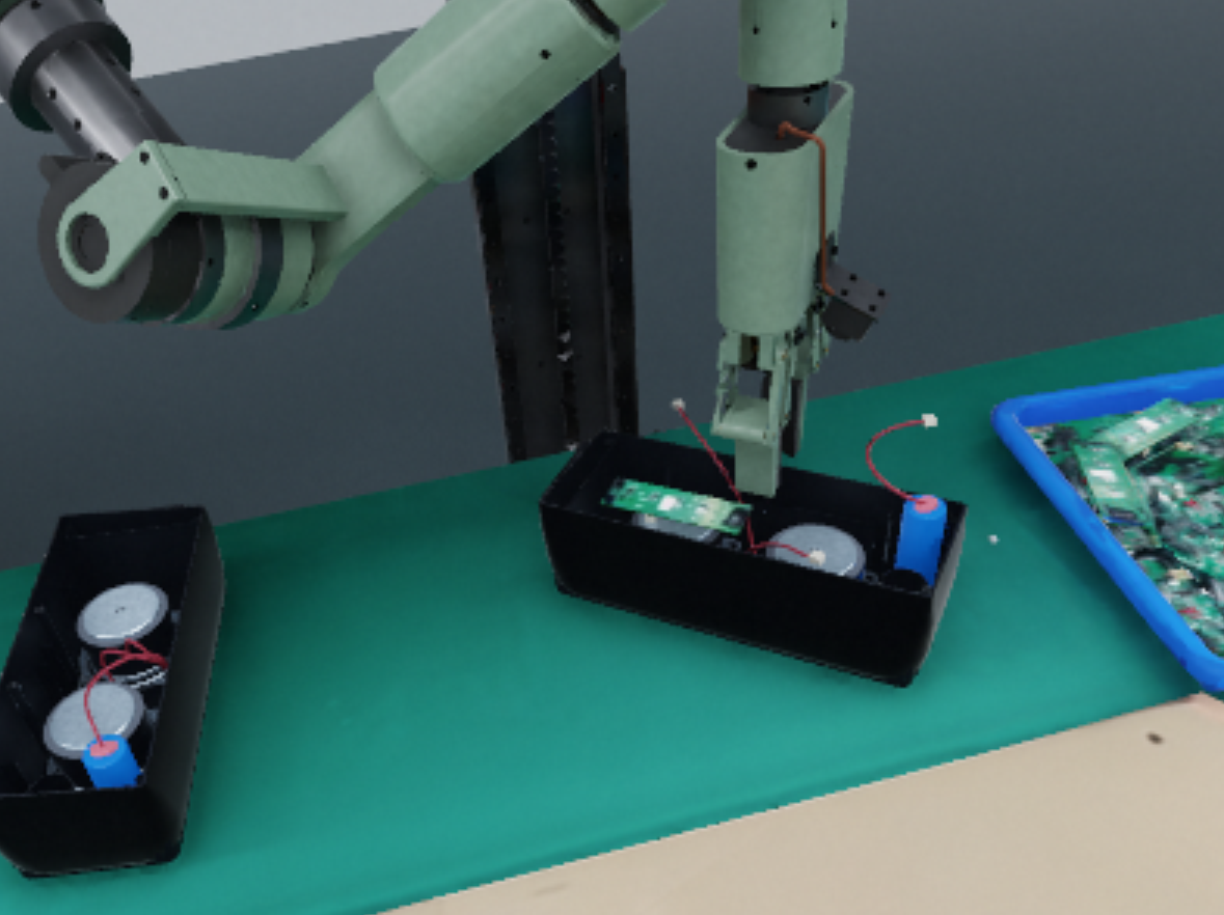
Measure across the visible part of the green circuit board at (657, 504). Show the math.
Actual span ≈ 8.2 cm
Edge pixels: (607, 494), (744, 523)
Span in pixels = sqrt((744 - 607)^2 + (523 - 494)^2) = 140 px
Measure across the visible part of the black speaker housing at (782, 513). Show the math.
Actual span ≈ 22.9 cm
Edge pixels: (573, 456), (959, 563)
Span in pixels = sqrt((959 - 573)^2 + (563 - 456)^2) = 401 px
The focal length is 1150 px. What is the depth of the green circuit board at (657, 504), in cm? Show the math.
Distance from the camera = focal length * actual span / span in pixels = 1150 * 8.2 / 140 = 67.4 cm
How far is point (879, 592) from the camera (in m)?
0.579
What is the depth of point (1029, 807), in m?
0.532
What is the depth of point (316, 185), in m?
0.537
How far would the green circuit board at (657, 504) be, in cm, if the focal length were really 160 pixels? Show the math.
Distance from the camera = focal length * actual span / span in pixels = 160 * 8.2 / 140 = 9.4 cm
